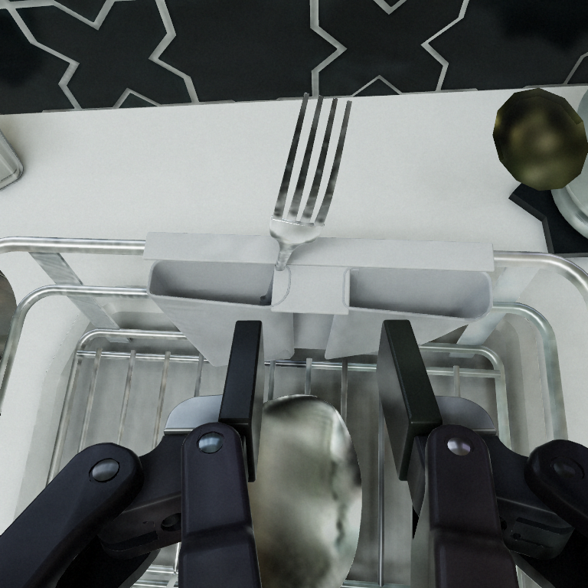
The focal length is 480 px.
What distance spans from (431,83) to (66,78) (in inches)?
12.06

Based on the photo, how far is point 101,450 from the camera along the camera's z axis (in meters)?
0.092

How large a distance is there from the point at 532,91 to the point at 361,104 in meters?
0.236

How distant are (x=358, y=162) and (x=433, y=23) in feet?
0.369

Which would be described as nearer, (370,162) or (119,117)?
(370,162)

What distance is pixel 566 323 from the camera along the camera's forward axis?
1.131 feet

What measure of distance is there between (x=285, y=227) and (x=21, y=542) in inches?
5.17

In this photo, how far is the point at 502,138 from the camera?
216 mm

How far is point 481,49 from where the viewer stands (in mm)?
375

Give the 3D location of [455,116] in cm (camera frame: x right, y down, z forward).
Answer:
(13.8, -15.2, 40.9)

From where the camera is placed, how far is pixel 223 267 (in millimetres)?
237

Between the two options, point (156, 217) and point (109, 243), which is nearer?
point (109, 243)

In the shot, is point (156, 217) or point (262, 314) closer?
point (262, 314)

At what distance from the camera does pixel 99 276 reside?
377 millimetres

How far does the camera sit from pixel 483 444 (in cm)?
9.3

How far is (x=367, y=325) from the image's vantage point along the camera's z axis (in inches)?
9.46

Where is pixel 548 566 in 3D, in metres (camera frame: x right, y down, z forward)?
(0.051, 0.054, 0.095)
